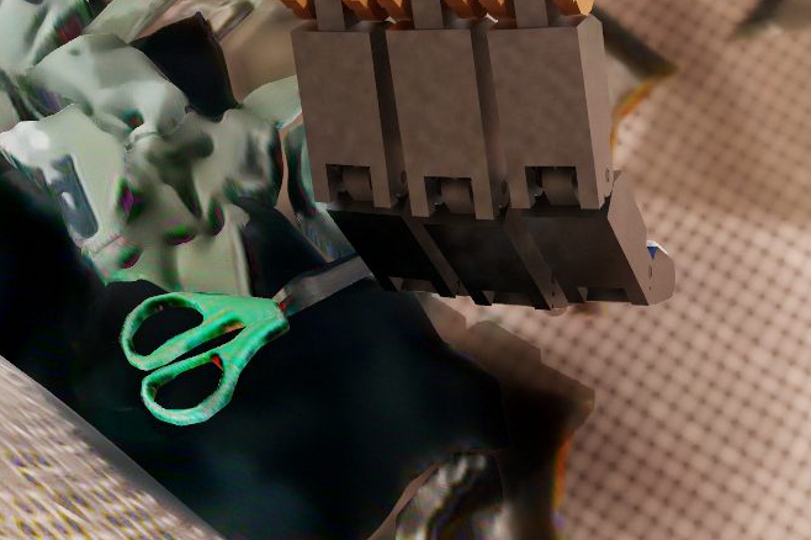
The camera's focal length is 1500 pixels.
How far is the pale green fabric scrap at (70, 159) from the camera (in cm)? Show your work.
True size ≈ 6.1 cm
Opposite edges: (38, 120), (124, 226)
Apparent size = sqrt((124 - 38)^2 + (226 - 120)^2) = 136 px
Distance = focal length * true size / apparent size = 1500 * 6.1 / 136 = 67.3 cm
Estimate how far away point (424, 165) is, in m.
0.521
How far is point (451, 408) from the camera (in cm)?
61.9
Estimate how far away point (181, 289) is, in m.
0.631
